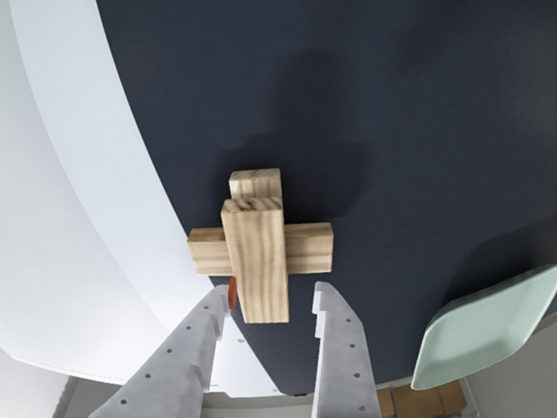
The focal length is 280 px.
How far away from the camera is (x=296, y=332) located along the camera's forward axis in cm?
18.5

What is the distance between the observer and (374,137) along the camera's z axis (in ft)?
0.380

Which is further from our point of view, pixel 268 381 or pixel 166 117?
pixel 268 381

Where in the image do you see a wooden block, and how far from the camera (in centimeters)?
(267, 273), 11.4 centimeters

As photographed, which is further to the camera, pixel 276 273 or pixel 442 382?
pixel 442 382

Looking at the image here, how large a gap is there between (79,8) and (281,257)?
148mm

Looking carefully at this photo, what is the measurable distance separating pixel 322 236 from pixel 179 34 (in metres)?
0.103

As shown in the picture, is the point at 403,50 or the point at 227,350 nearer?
the point at 403,50

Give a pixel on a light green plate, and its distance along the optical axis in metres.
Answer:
(512,315), 0.184 metres

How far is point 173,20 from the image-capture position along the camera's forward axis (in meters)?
0.090

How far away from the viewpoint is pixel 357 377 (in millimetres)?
59

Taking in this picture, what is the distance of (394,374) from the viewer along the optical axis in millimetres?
229

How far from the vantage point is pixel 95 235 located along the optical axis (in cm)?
15.6

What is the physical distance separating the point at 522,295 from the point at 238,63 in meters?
0.272

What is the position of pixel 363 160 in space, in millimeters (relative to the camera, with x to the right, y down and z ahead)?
(38, -22, 121)

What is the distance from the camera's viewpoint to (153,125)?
0.113 metres

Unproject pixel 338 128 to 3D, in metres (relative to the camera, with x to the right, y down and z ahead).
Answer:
(0.026, -0.034, 0.114)

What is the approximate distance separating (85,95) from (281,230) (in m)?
0.113

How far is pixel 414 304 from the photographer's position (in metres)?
0.173
